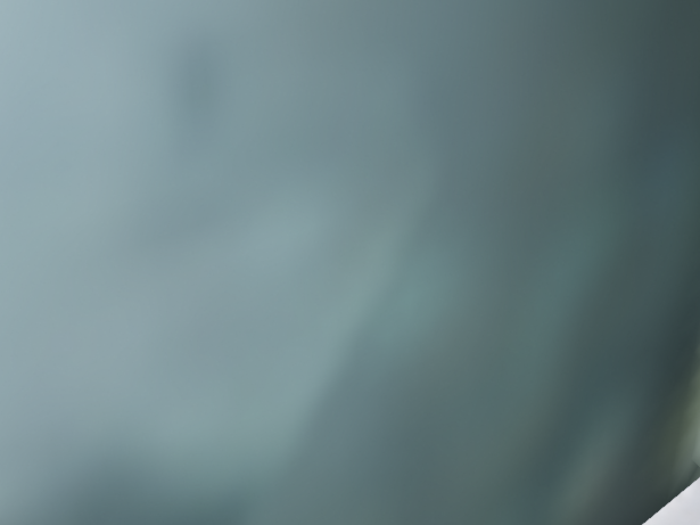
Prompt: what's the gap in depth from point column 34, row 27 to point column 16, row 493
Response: 0.20 m.

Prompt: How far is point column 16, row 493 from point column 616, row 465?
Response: 1.58 m.

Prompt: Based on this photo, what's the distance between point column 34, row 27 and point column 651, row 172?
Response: 1.35 m.

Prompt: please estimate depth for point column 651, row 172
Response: 1.97 m.

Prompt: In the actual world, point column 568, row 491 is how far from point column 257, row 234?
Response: 1.25 m.

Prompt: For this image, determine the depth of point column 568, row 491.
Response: 2.23 m.

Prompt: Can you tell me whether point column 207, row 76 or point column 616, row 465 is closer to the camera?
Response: Point column 207, row 76.

